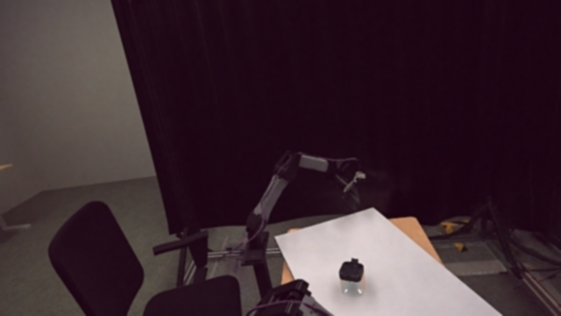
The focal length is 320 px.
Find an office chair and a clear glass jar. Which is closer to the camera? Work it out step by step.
Office chair: at (95, 275), depth ≈ 120.9 cm
Clear glass jar: at (349, 272), depth ≈ 108.7 cm
Depths: 108.7 < 120.9
Closer: clear glass jar
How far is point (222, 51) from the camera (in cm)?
258.2
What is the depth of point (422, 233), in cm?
139.5
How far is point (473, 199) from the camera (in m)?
2.25
